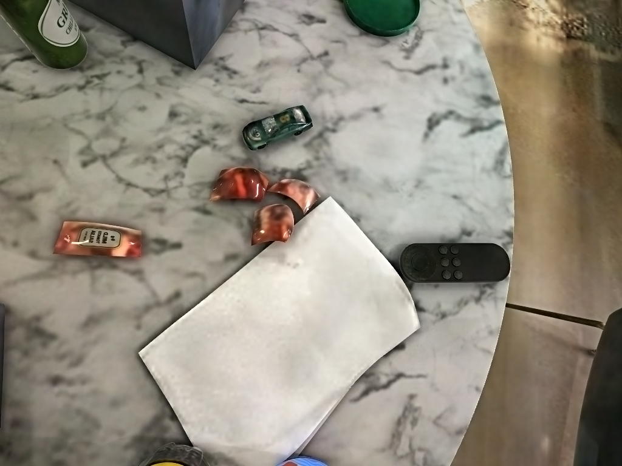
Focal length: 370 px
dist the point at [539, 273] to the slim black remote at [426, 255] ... 1072 mm
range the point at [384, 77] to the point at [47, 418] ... 451 mm
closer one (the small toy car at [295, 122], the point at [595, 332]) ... the small toy car at [295, 122]
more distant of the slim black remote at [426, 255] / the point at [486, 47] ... the point at [486, 47]
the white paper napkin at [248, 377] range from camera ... 312 mm
